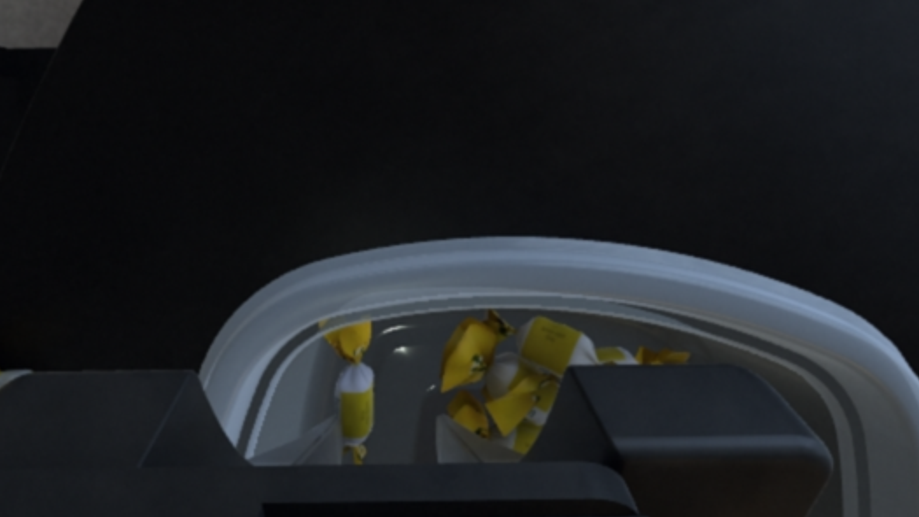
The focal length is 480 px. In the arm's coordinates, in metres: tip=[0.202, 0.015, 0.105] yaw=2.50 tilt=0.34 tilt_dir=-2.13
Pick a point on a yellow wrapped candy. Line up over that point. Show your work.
Yellow wrapped candy: pixel (356, 379)
Spot straight below the gripper: (390, 403)
Error right in the image: about -0.011 m
Error up in the image: about 0.016 m
Image right, in the arm's axes = (cos(yaw), sin(yaw)) = (cos(2.50), sin(2.50)) = (-0.801, 0.598)
Image up, in the arm's axes = (-sin(yaw), cos(yaw)) = (-0.598, -0.801)
Move = error right * image right + error up * image up = -0.011 * (-0.801, 0.598) + 0.016 * (-0.598, -0.801) = (-0.001, -0.019) m
Goal = tip + move = (0.202, 0.015) + (-0.001, -0.019) = (0.201, -0.004) m
Distance to move = sqrt((-0.001)^2 + (-0.019)^2) = 0.019 m
Lined up already (within 0.02 m)? 0.019 < 0.02, so yes
